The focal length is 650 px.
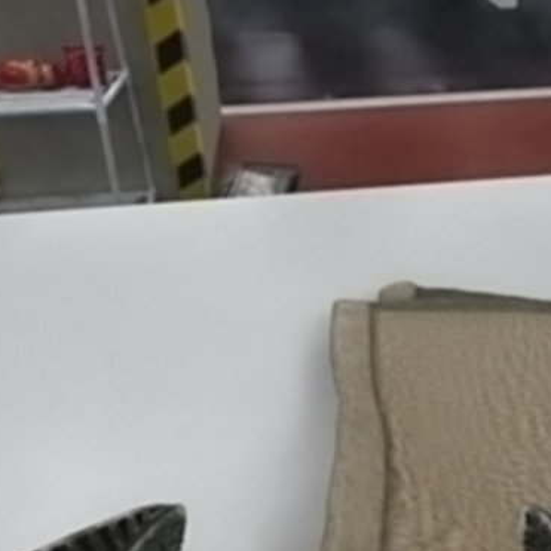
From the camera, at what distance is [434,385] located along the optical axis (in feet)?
0.795

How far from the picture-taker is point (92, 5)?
1.780 m

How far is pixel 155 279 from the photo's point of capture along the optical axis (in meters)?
0.330

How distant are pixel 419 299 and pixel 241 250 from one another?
0.108 m

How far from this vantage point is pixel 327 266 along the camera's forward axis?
1.074 feet

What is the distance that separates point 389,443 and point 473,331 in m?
0.082

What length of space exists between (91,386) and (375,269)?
142mm

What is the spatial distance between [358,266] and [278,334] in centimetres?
6.4

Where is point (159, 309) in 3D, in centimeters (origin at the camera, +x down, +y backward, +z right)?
(1.6, -31.0, -5.3)

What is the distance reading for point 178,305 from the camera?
1.021 ft

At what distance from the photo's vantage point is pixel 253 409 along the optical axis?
252 mm

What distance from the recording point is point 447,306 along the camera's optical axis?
10.79 inches

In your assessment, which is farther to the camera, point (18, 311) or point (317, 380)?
point (18, 311)

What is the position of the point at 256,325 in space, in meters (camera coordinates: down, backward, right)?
(0.022, -0.293, -0.008)

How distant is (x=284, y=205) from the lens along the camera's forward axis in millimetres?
383

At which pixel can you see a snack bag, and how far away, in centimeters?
(45,69), 167.5 centimeters

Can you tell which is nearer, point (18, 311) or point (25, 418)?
point (25, 418)

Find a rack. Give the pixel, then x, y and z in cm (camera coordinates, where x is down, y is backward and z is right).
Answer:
[3,103], at (-41.9, -163.0, -65.1)
